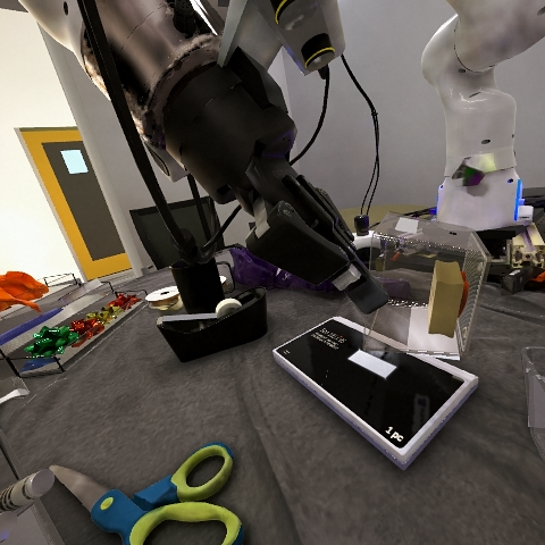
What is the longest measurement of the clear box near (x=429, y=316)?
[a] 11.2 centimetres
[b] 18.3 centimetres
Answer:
[a] 11.2 centimetres
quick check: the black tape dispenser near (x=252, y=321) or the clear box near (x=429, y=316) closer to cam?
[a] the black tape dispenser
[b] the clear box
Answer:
[b] the clear box
